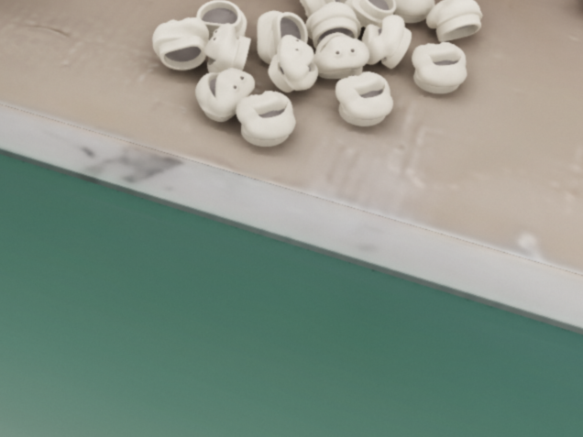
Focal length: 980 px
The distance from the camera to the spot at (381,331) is 0.37 m.
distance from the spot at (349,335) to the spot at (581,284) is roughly 0.09 m
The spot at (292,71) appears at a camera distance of 0.43 m.
